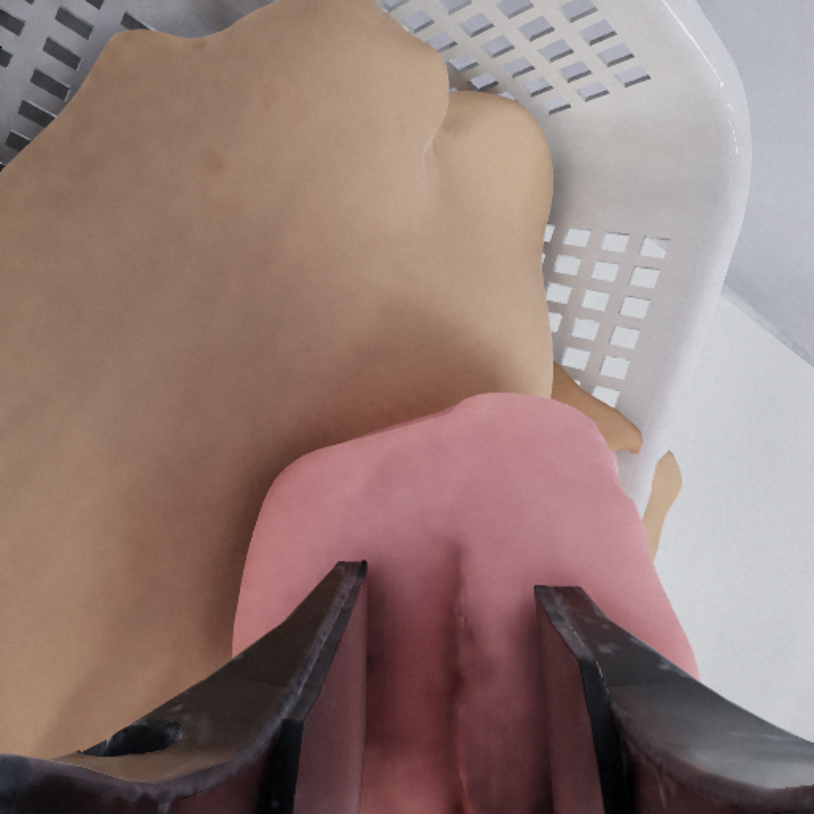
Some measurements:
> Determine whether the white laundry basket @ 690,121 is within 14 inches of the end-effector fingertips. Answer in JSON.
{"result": true}
